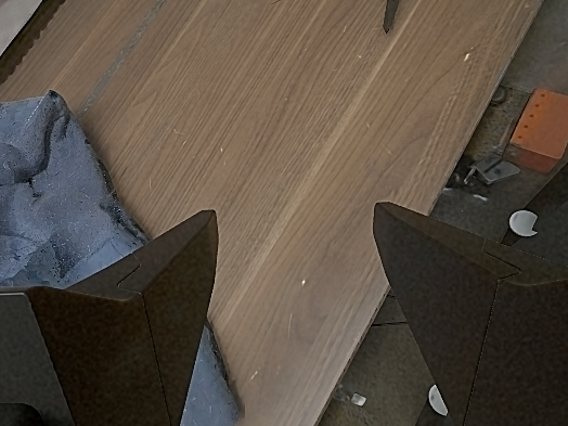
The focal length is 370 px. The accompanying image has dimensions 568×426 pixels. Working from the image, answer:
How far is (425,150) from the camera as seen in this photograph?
0.36m

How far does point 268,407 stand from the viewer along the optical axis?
12.83 inches

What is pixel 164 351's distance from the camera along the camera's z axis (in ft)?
0.22

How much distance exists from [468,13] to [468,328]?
0.42 m

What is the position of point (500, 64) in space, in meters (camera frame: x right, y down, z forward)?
(0.205, -0.146, 0.363)

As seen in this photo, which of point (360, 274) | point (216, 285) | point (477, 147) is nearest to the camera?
point (360, 274)

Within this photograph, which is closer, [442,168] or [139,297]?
[139,297]

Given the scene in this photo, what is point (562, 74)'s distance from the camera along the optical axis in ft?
3.57

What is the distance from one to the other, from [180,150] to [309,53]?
192mm

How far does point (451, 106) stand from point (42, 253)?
16.40 inches

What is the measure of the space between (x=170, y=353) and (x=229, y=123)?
0.38 m

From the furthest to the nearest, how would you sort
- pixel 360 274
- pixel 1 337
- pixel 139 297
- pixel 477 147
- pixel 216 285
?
pixel 477 147 → pixel 216 285 → pixel 360 274 → pixel 139 297 → pixel 1 337

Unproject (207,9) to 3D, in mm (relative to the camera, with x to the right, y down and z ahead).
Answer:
(-112, -292, 499)

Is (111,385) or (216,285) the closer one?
(111,385)

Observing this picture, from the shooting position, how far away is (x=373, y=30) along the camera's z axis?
0.41 metres

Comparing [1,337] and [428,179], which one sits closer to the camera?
[1,337]

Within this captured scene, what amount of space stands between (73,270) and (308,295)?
230mm

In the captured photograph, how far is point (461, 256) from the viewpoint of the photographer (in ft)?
0.23

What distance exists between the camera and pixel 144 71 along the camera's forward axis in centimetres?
49.5

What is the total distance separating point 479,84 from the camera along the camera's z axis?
1.190ft

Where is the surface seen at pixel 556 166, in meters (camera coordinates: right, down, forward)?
(0.793, -0.146, 1.143)

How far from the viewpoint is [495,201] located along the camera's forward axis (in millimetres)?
1157

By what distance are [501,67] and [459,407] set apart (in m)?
0.38
